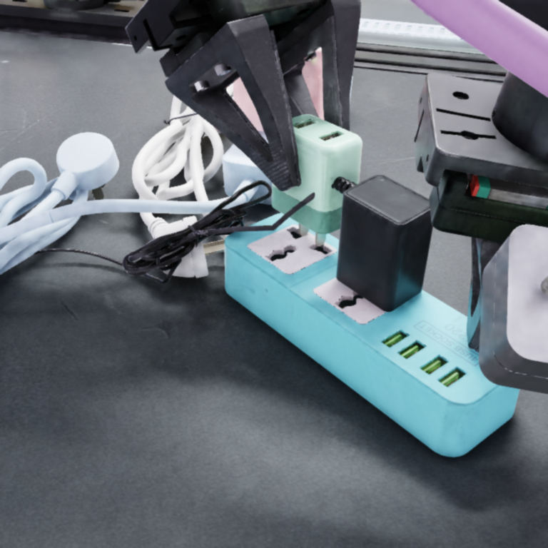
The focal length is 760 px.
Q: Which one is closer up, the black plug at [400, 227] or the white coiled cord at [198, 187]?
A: black plug
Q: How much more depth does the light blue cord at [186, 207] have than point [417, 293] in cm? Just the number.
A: 6.8
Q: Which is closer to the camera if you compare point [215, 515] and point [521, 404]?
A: point [215, 515]
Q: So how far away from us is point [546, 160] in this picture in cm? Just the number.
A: 24.5
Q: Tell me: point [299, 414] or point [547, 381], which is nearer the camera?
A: point [547, 381]
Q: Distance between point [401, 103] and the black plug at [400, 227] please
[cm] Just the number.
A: 33.0
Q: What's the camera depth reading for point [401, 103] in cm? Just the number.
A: 61.7
